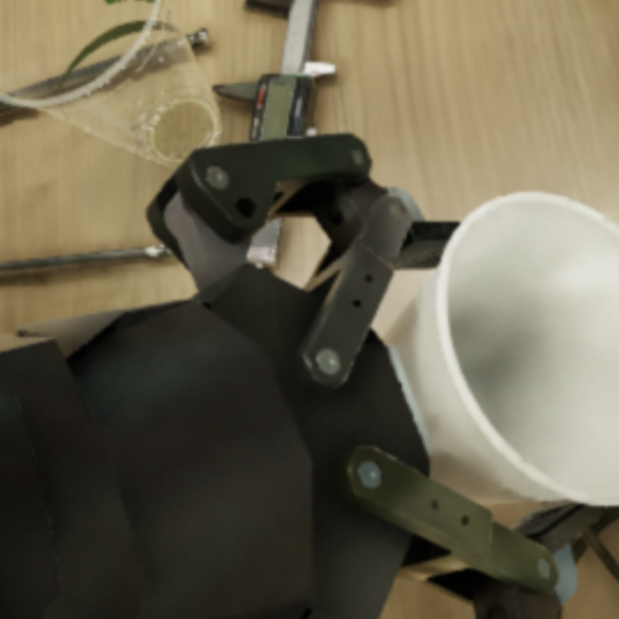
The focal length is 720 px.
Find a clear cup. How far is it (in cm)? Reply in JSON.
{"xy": [86, 65], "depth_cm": 37.2}
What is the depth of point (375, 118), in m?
0.393
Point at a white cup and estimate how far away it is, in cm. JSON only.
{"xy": [597, 370], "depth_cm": 24.3}
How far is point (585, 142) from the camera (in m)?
0.367
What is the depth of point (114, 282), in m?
0.393
